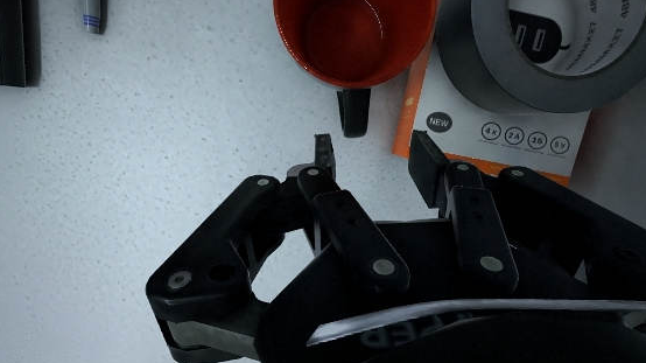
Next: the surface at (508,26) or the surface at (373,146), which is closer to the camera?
The surface at (508,26)

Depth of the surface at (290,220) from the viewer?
12.3 cm

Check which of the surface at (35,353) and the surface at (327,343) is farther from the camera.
The surface at (35,353)

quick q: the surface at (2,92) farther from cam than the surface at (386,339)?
Yes

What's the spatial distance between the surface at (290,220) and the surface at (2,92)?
28.4 cm

